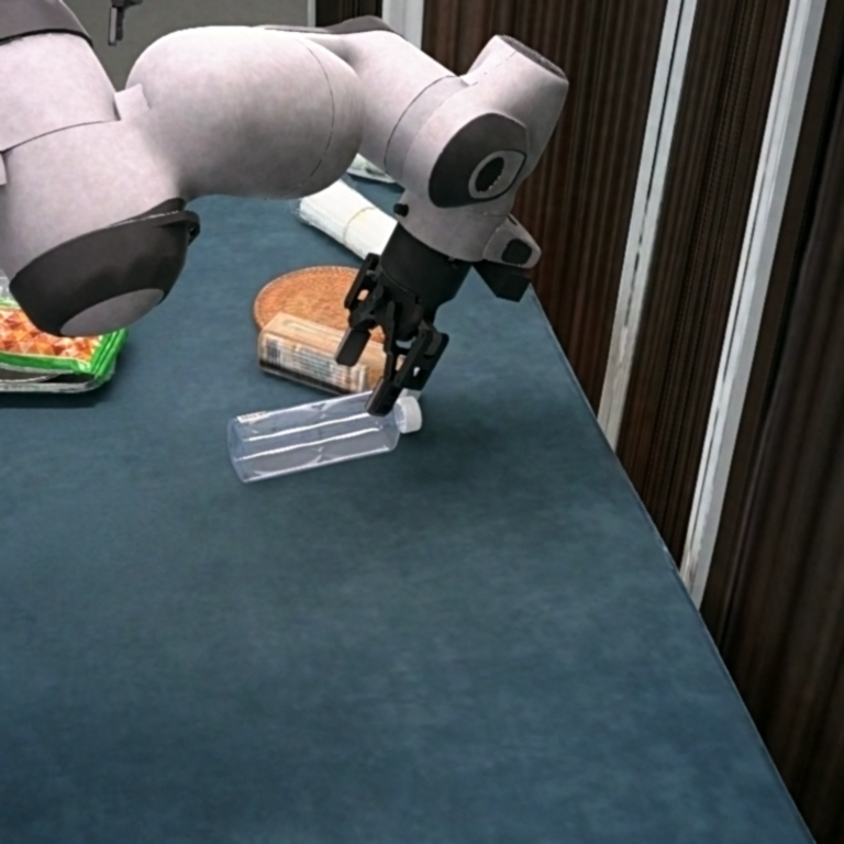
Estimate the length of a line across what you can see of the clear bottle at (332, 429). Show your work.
Physical size ≈ 16.1 cm
Opposite edges: (229, 452), (403, 414)
Apparent size = √((403 − 229)² + (452 − 414)²) = 178 px
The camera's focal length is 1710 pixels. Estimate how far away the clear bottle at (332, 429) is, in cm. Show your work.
Depth = focal length × physical size ÷ apparent size = 1710 × 16.1 ÷ 178 = 154.7 cm
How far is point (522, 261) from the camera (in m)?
1.484
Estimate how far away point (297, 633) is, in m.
1.395
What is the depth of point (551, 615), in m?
1.425
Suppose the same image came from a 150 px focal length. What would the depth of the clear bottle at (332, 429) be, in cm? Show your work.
Depth = focal length × physical size ÷ apparent size = 150 × 16.1 ÷ 178 = 13.6 cm
